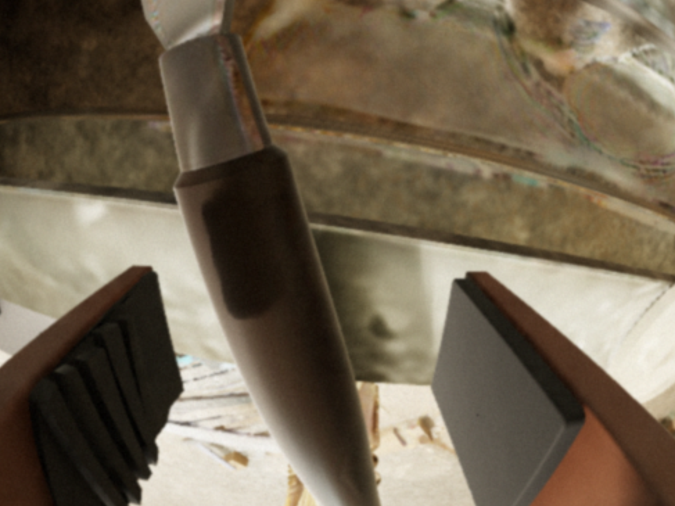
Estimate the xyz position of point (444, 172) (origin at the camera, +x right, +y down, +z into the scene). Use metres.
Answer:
(0.049, -0.037, 0.153)

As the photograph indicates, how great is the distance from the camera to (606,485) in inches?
0.79

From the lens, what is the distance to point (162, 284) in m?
0.10

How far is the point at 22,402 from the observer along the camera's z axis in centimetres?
2.3

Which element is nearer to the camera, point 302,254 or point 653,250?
point 302,254

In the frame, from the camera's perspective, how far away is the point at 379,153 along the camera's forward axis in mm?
150

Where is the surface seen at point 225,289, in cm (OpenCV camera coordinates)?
(-2.3, 0.8, 7.0)

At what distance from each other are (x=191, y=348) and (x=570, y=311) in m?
0.14

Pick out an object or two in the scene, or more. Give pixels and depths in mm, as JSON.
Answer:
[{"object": "long dark handled chisel", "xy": [219, 122], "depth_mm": 59}]

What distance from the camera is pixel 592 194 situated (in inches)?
6.30

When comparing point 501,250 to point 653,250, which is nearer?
point 501,250

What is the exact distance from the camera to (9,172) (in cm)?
14.7

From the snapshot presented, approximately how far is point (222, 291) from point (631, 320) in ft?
0.52

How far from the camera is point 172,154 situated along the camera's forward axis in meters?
0.15

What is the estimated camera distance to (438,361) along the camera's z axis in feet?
0.21

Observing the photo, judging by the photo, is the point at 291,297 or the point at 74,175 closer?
the point at 291,297

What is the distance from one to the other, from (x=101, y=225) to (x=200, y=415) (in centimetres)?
59.6

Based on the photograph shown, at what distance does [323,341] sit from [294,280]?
19mm
